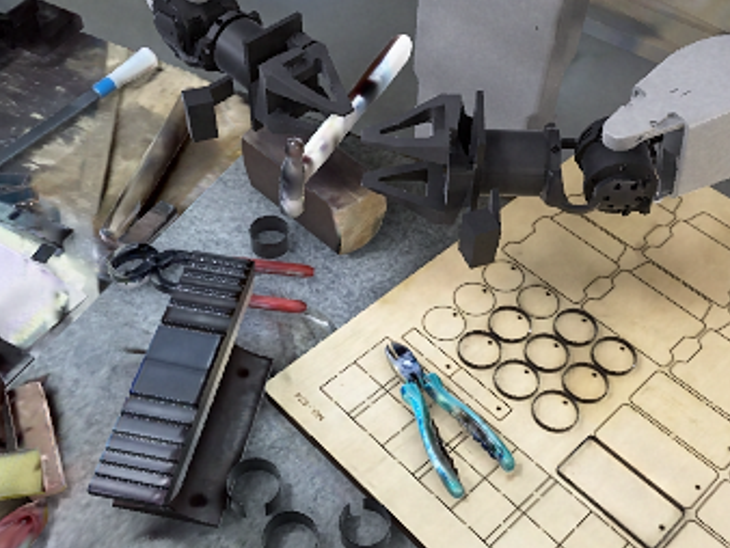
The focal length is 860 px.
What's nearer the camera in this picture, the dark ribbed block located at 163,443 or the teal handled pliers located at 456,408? The dark ribbed block sits closer.
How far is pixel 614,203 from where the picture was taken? Depth: 0.726 m.
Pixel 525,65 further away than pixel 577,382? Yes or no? Yes.
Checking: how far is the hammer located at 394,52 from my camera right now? The hammer located at 394,52 sits about 0.825 m away.
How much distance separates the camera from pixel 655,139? The depth is 0.742 m.
